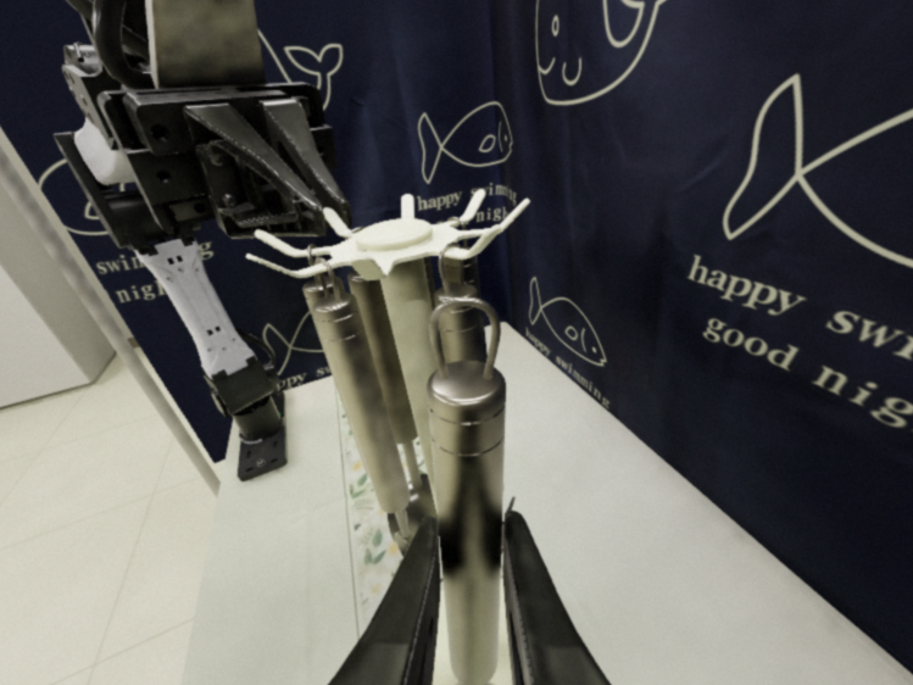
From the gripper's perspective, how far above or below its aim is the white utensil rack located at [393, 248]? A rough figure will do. Shift 6 centimetres up to line up.
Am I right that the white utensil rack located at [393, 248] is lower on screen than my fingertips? No.
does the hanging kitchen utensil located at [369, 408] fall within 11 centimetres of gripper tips yes
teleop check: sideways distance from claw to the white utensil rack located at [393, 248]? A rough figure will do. Just about 3 centimetres to the left.
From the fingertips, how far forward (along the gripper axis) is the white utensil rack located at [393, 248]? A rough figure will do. The white utensil rack located at [393, 248]: 6 centimetres.
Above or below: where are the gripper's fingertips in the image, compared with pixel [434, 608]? The gripper's fingertips appear above pixel [434, 608] in the image.
